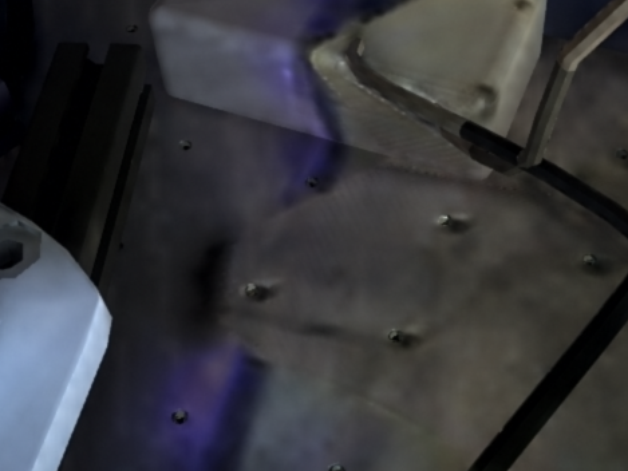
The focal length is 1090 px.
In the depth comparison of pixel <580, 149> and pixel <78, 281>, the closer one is pixel <78, 281>.
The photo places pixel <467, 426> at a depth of twenty-six centimetres.
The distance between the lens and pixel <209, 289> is twenty-nine centimetres.
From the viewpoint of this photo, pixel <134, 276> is twenty-nine centimetres away.
